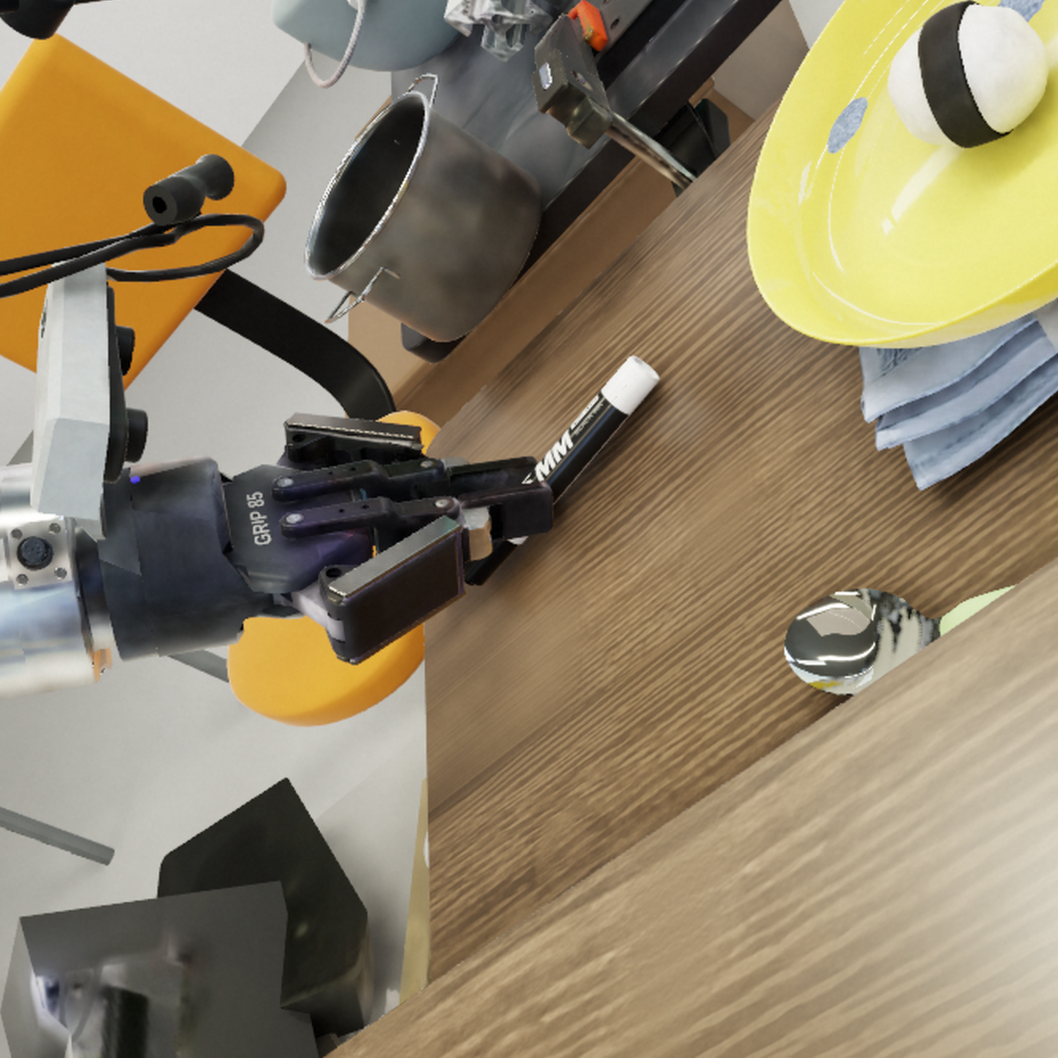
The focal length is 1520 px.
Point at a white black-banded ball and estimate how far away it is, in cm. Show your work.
Position in the image: (979, 83)
Edge pixels: (919, 28), (1016, 125)
Size in pixels = sqrt((1016 - 919)^2 + (125 - 28)^2) = 137 px
Real size: about 3.9 cm
Depth = focal length * real size / size in pixels = 1520 * 3.9 / 137 = 43.3 cm
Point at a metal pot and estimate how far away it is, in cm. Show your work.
Position in the image: (400, 201)
Edge pixels: (329, 313), (498, 153)
Size in pixels = sqrt((498 - 329)^2 + (313 - 153)^2) = 233 px
Real size: about 10.3 cm
Depth = focal length * real size / size in pixels = 1520 * 10.3 / 233 = 67.2 cm
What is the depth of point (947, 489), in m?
0.444
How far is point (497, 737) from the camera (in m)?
0.577
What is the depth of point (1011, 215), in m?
0.425
